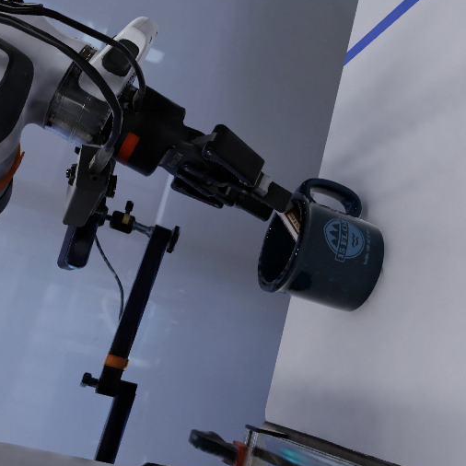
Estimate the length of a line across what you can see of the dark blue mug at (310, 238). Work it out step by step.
Physical span ≈ 12.9 cm
Edges: (267, 228), (384, 257)
Span in pixels = √((384 - 267)² + (257 - 228)²) = 121 px
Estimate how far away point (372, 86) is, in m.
0.729
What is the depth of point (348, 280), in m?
0.554
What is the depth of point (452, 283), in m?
0.459
